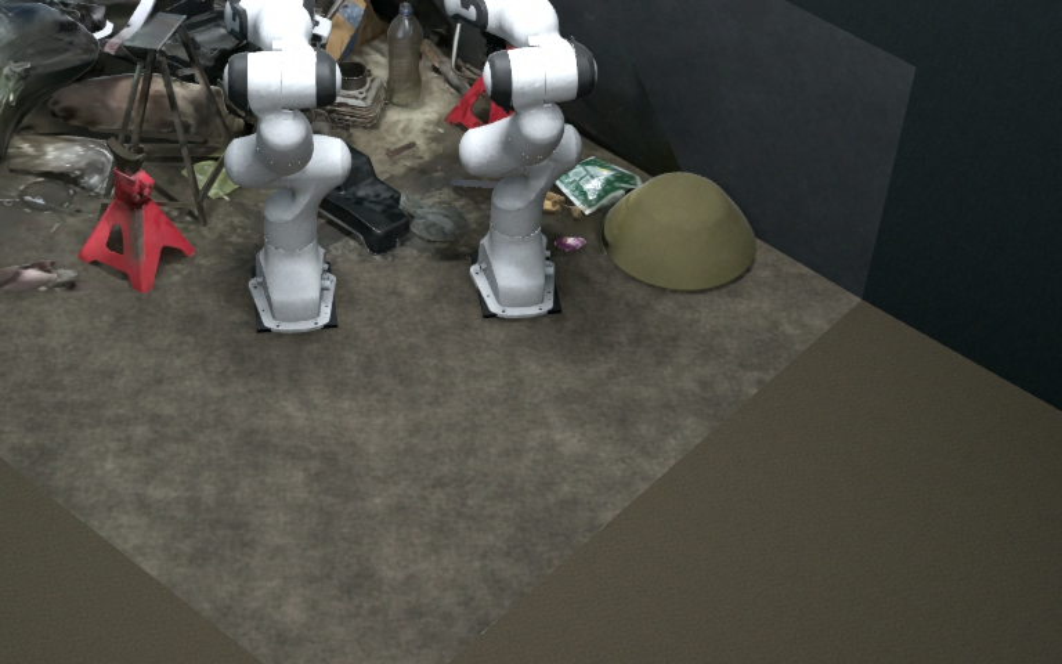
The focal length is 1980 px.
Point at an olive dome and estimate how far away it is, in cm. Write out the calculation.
Location: (712, 231)
Endpoints: (635, 189), (721, 284)
Apparent size = √((721 - 635)² + (284 - 189)²) = 128 px
Physical size ≈ 28.7 cm
Depth = focal length × physical size / apparent size = 1980 × 28.7 / 128 = 444.0 cm
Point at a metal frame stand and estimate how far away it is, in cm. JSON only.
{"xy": [155, 32], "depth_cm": 419.5}
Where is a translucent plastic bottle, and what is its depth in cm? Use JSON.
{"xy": [411, 54], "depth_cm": 465.1}
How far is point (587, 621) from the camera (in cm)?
365.2
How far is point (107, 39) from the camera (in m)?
4.55
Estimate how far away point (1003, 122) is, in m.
3.86
